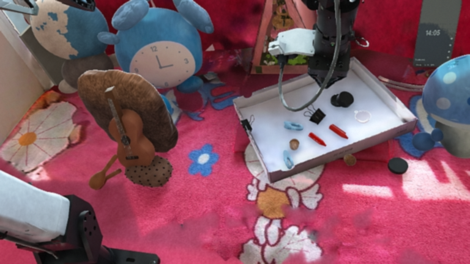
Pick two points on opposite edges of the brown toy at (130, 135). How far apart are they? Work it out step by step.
Real size ≈ 20.8 cm
Opposite edges: (123, 71), (136, 183)
Size in the image = sqrt((136 - 123)^2 + (183 - 71)^2) = 113 px
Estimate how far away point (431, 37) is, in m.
0.717
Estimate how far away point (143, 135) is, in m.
0.620
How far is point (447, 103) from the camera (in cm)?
51.4
